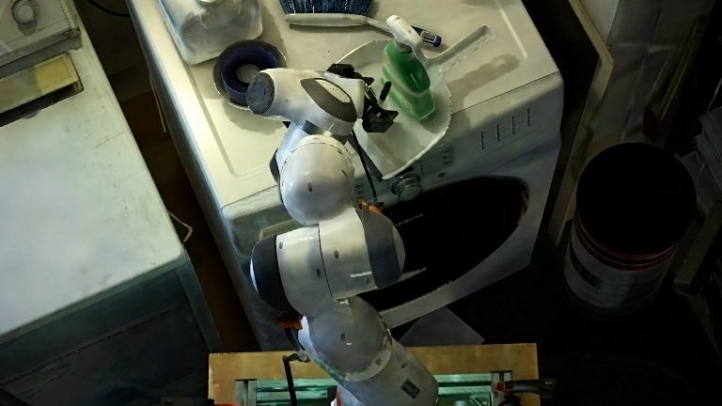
**Along the viewing direction, how far away is the large cylindrical container near (639, 216)?**
Close to 3.36m.

**Along the viewing direction, how far away is the surface at (483, 88)?**
Close to 2.91m.

**Along the viewing direction, how far away is the surface at (649, 383)?**
Close to 3.74m.

**Along the viewing direction, how far away is the surface at (61, 387)?**
Close to 3.18m.

**Along the viewing direction, how far away is the surface at (321, 162)?**
Close to 2.22m.

**Along the viewing direction, how far away is the surface at (559, 285)?**
Close to 3.84m.

